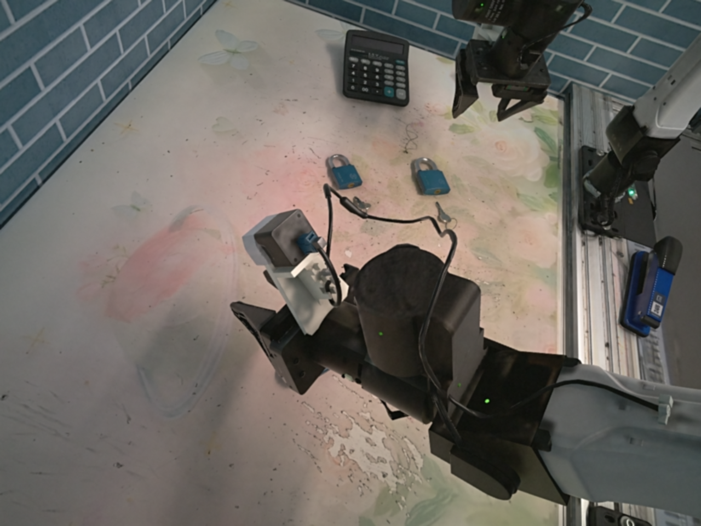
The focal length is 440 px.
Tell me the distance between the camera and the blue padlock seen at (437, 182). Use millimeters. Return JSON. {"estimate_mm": 684}
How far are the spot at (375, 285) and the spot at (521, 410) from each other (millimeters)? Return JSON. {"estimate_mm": 112}
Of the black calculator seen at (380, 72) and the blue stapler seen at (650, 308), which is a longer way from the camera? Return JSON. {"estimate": "black calculator"}
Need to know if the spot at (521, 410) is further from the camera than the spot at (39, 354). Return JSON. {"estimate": false}
